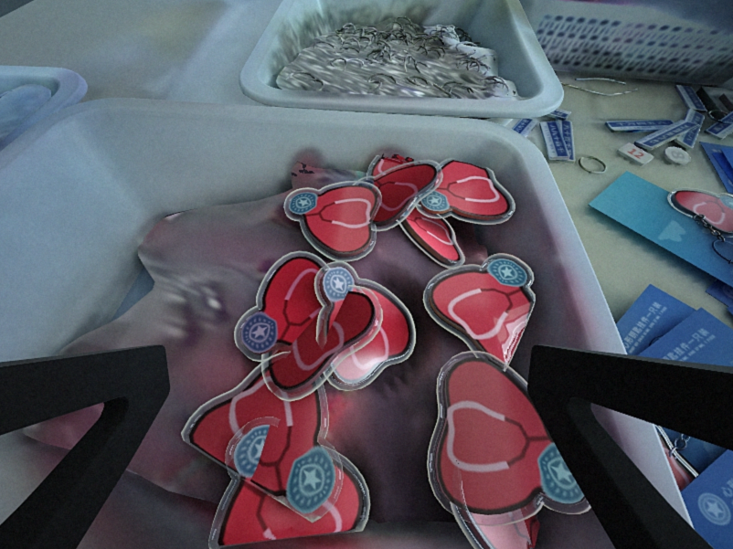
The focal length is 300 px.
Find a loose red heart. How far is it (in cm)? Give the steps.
Position in the image: (261, 330)
Endpoints: (252, 360), (315, 254)
Span in the image = √((315 − 252)² + (360 − 254)²) = 123 px
Actual span ≈ 5.6 cm
Depth = focal length × actual span / span in the image = 300 × 5.6 / 123 = 13.7 cm
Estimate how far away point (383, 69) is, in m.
0.286
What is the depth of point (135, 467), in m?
0.129
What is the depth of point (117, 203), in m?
0.226
